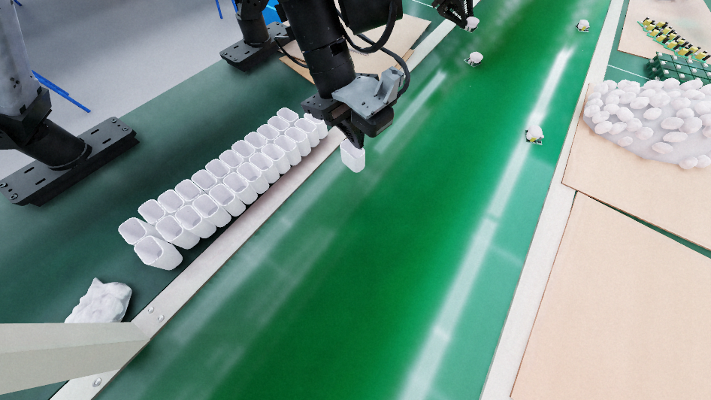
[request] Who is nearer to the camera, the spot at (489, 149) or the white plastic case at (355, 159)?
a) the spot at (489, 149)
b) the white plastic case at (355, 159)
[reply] b
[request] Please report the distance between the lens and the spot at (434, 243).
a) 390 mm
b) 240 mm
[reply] a
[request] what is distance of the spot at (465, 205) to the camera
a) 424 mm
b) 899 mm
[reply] a
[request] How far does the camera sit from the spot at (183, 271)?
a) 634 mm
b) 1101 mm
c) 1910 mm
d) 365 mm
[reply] d
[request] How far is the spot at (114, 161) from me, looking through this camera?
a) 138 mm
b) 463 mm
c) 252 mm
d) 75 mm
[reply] b
